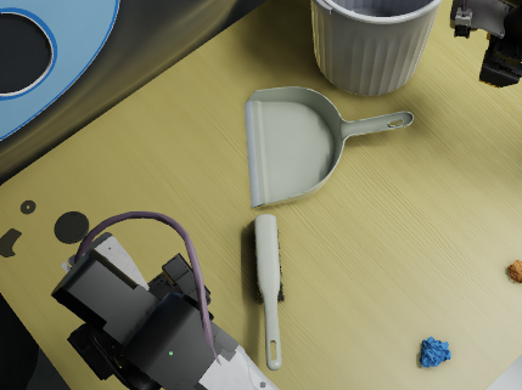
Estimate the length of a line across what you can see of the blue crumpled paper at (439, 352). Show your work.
Physical size ≈ 4.7 cm
Opposite edges: (421, 351), (451, 354)
Size in pixels = √((451 − 421)² + (354 − 351)²) = 30 px
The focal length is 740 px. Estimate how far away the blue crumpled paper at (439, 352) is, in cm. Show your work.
Depth = focal length × physical size / size in pixels = 740 × 4.7 / 30 = 115.9 cm
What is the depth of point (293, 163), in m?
1.29
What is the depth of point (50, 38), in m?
0.84
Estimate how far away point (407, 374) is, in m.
1.15
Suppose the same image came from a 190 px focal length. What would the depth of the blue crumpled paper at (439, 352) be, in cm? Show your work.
Depth = focal length × physical size / size in pixels = 190 × 4.7 / 30 = 29.8 cm
